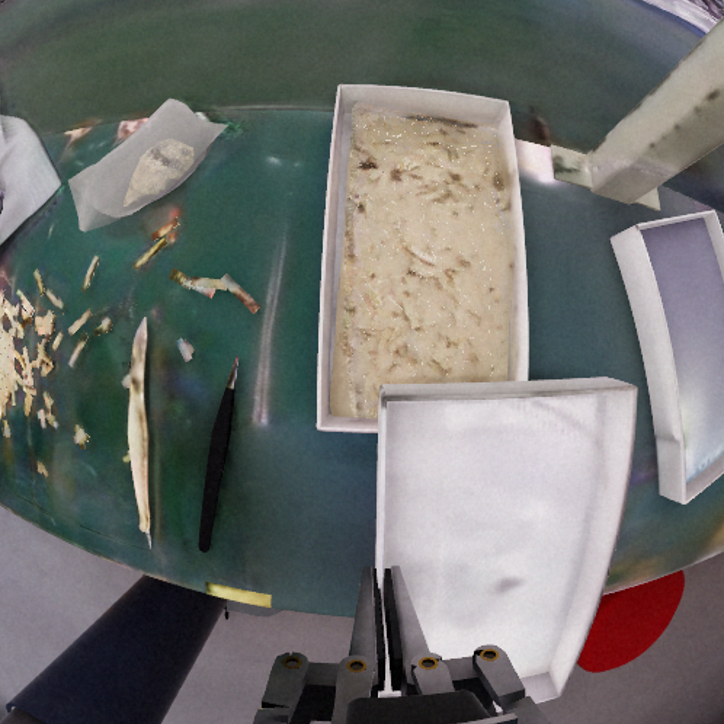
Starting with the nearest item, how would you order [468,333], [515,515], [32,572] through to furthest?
[515,515] < [468,333] < [32,572]

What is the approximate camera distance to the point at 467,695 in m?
0.05

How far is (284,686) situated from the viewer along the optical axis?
0.251ft

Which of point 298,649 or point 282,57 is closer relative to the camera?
point 282,57

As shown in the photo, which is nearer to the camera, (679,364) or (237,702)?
(679,364)

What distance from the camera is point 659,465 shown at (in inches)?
8.54

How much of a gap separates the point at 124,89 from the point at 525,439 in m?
0.40

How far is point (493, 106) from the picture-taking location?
0.19 metres

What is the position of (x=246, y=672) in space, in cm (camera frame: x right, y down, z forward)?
(-39.4, 109.4, 94.7)

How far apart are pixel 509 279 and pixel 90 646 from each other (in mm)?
670

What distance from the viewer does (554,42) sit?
0.733ft

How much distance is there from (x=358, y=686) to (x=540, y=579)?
0.437ft

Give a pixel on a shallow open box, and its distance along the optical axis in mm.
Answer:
(686,317), 201 mm

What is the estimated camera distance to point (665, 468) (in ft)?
0.69

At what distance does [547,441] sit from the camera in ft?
0.53

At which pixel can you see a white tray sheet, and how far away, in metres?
(19, 150), 0.200 metres

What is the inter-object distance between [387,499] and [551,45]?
39.4 centimetres

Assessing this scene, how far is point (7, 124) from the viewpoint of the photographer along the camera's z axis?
0.20 metres

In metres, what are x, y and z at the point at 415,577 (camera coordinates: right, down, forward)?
(0.027, 0.111, 0.168)

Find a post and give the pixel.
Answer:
(668, 138)
